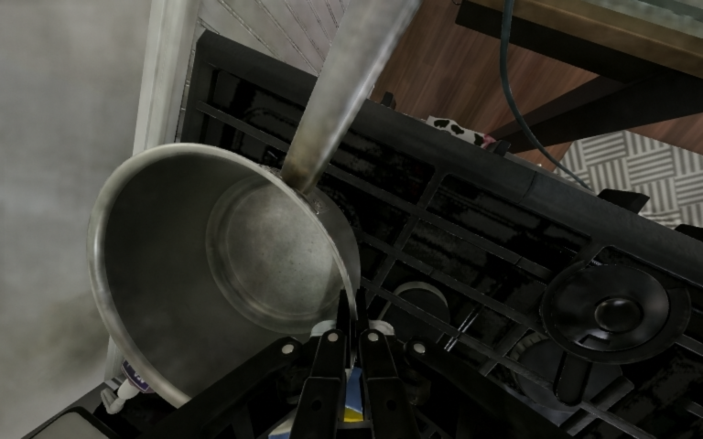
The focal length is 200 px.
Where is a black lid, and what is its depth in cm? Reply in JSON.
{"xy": [615, 326], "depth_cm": 17.9}
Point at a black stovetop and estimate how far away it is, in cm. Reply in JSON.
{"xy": [472, 158], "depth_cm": 18.8}
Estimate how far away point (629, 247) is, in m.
0.173
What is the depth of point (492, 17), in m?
0.276
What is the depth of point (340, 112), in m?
0.092
